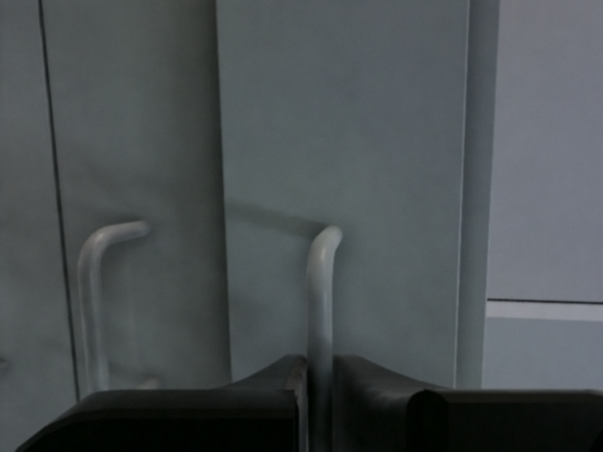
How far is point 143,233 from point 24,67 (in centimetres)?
8.2

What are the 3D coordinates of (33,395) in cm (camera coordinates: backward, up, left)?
(-15.7, -7.5, 11.9)

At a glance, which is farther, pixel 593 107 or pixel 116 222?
pixel 593 107

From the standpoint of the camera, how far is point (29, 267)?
0.490ft

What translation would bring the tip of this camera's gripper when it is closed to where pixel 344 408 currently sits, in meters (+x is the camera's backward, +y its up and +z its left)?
(0.024, 0.007, -0.004)

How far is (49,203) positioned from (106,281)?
0.130 feet

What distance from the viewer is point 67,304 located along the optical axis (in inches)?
5.84

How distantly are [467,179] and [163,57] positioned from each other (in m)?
0.113

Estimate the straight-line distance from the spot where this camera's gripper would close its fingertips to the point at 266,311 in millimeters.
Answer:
30

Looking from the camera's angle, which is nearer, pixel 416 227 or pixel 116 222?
pixel 416 227

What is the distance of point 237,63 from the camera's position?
10.8 centimetres

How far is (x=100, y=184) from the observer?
0.138 metres

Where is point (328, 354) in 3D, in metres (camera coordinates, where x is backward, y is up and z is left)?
(-0.081, -0.029, -0.006)

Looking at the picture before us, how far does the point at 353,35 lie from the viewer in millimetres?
100

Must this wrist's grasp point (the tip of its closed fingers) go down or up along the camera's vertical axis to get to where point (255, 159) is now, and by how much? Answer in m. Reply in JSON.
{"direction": "up", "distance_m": 0.065}

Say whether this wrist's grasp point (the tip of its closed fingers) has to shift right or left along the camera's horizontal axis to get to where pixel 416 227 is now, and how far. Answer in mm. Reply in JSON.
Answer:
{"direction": "right", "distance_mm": 29}

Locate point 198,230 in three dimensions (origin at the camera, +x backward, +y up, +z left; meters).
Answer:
(-0.132, -0.002, 0.038)

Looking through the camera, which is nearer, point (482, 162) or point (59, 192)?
point (482, 162)

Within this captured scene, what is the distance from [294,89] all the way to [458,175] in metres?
0.054

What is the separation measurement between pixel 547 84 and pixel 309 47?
379 mm

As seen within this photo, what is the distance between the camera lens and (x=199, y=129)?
5.00 inches

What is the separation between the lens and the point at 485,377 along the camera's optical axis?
15.76 inches

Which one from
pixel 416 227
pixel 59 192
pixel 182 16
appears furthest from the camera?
pixel 59 192

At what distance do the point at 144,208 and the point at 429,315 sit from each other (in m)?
0.108

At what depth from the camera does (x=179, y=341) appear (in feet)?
0.456

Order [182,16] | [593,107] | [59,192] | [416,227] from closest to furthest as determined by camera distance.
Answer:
[416,227] → [182,16] → [59,192] → [593,107]

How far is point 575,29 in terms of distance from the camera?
36.0 cm
